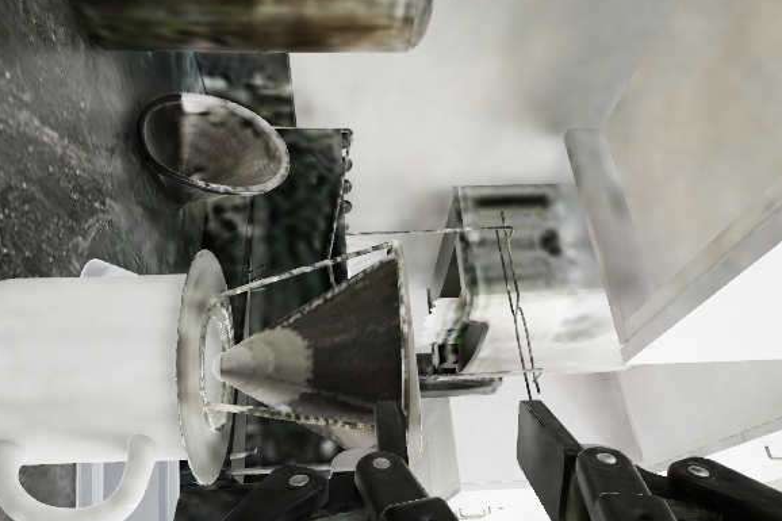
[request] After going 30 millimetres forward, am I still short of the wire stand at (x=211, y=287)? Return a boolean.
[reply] true
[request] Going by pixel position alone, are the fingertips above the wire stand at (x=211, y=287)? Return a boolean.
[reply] False.
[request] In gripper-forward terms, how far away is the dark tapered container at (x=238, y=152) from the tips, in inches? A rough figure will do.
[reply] About 14 inches, forward only.
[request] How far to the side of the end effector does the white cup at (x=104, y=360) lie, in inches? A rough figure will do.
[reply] 5 inches to the left.
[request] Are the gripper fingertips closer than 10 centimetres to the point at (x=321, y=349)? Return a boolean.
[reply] true
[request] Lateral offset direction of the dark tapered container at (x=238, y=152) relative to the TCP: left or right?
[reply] Pretty sure it's left.
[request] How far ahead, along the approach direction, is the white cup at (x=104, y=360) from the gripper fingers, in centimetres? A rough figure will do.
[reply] The white cup at (x=104, y=360) is 3 centimetres ahead.
